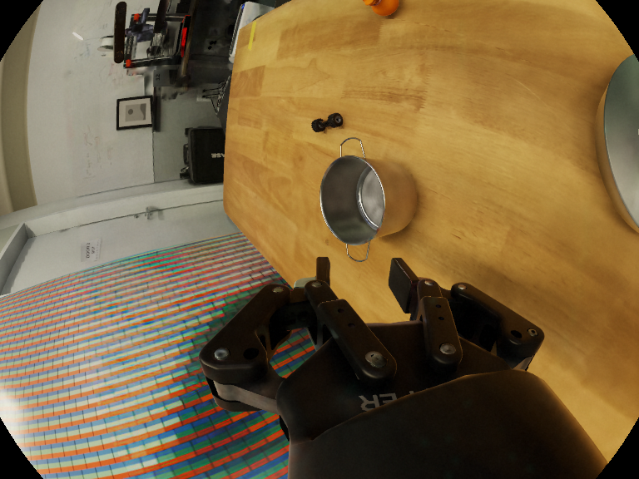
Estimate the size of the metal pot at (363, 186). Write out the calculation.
Actual size ≈ 10.8 cm
Edge pixels: (327, 224), (398, 163)
Apparent size = √((398 - 327)² + (224 - 163)²) = 94 px
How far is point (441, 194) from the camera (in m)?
0.242
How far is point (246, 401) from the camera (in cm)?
7.0
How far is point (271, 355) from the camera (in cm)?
10.4
